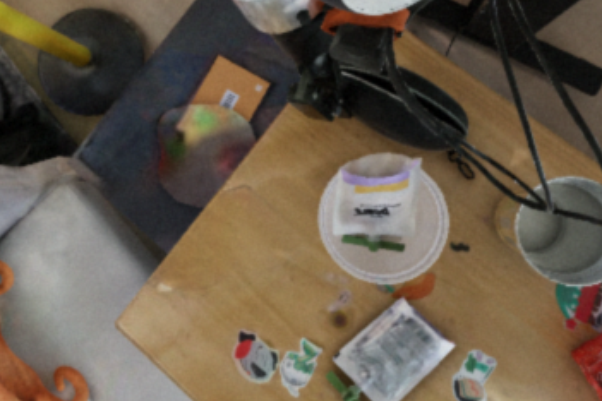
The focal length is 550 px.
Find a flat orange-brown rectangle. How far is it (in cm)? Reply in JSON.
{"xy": [227, 84], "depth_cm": 122.7}
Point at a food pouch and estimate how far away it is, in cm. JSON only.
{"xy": [395, 184], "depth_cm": 48.0}
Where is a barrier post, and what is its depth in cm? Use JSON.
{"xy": [83, 43], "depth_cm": 167.9}
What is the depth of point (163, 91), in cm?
125.8
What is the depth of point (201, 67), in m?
1.248
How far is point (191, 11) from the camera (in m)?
1.266
